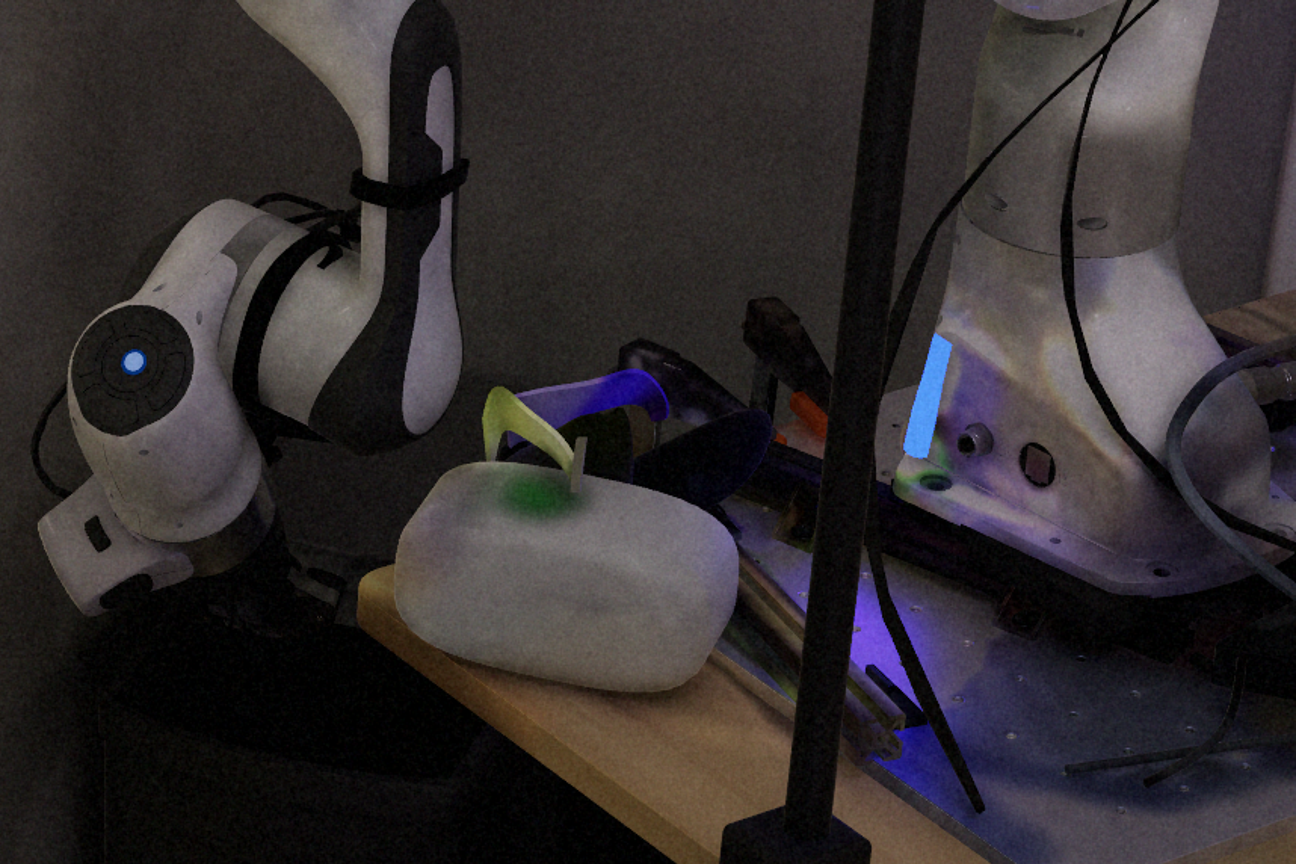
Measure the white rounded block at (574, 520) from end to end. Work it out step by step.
Real size ≈ 15.5 cm
Edge pixels: (430, 491), (738, 553)
Size in pixels = √((738 - 430)² + (553 - 491)²) = 314 px
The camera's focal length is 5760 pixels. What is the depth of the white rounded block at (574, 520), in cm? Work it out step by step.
Distance from the camera = focal length × real size / size in pixels = 5760 × 15.5 / 314 = 284.3 cm
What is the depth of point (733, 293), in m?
3.687
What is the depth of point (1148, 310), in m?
2.900
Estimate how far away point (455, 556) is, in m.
2.809
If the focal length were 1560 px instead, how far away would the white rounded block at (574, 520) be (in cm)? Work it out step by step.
Distance from the camera = focal length × real size / size in pixels = 1560 × 15.5 / 314 = 77.0 cm
